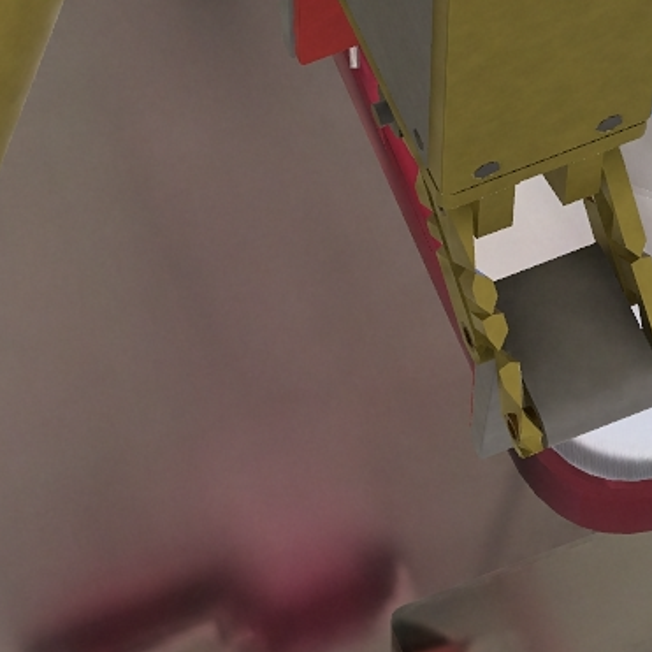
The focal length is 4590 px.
Tell me how far into the scene pixel column 422, row 120 sits, measured from the camera. Measure in centimetres. Number only.
78
Tell me how far into the scene pixel column 631, row 536 sits, measured from the camera. Measure in centimetres. Number only.
191
Tell me how far into the scene pixel column 522, row 153 sits, measured from the camera. Measure in centimetres. Number only.
78
Tell me how far into the scene pixel column 482, row 195 sits, measured from the camera. Measure in centimetres. Number only.
79
Tell me how far into the scene pixel column 533, row 345 sits, measured from the camera. Measure in centimetres. Number only.
82
